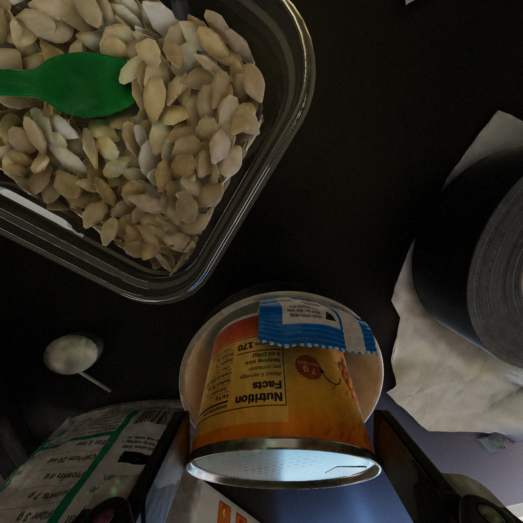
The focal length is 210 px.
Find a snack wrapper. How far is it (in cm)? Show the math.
Position in the image: (277, 314)
Endpoints: (258, 320), (370, 329)
Apparent size = sqrt((370 - 258)^2 + (329 - 320)^2) = 112 px
Real size ≈ 5.1 cm
Distance = focal length * real size / apparent size = 210 * 5.1 / 112 = 9.6 cm
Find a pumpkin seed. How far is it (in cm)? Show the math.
Position in the image: (186, 227)
Endpoints: (184, 231), (210, 216)
Apparent size = sqrt((210 - 184)^2 + (231 - 216)^2) = 30 px
Real size ≈ 1.7 cm
Distance = focal length * real size / apparent size = 210 * 1.7 / 30 = 11.9 cm
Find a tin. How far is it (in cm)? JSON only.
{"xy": [248, 403], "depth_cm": 8.4}
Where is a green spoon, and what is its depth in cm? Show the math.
Position in the image: (91, 78)
Endpoints: (67, 53), (67, 113)
Apparent size = 113 - 53 = 60 px
Real size ≈ 2.9 cm
Distance = focal length * real size / apparent size = 210 * 2.9 / 60 = 10.2 cm
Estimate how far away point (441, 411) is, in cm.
21.3
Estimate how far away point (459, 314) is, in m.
0.141
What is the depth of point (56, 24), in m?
0.101
